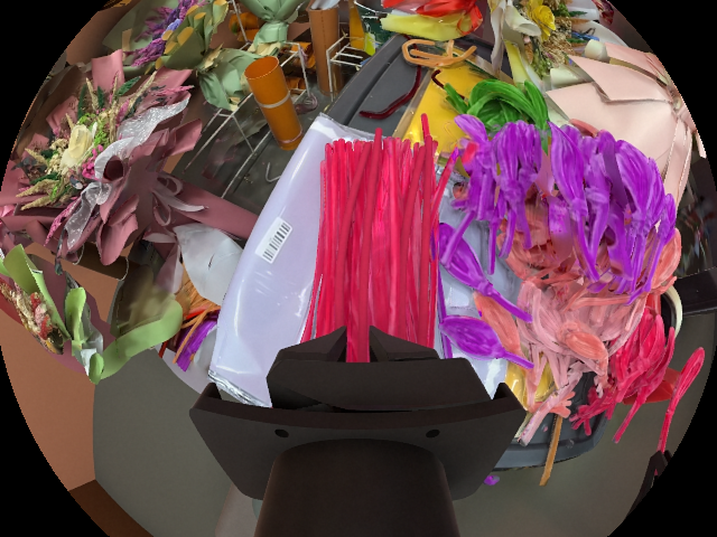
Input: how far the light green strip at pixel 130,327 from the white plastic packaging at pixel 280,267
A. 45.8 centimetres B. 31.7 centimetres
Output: A.
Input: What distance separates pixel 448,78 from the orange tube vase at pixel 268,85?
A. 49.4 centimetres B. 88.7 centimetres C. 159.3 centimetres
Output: A.
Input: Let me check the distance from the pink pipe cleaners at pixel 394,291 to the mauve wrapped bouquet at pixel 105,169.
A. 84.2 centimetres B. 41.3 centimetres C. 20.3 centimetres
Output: B.
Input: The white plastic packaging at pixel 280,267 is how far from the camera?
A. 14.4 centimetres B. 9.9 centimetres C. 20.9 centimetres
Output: C.
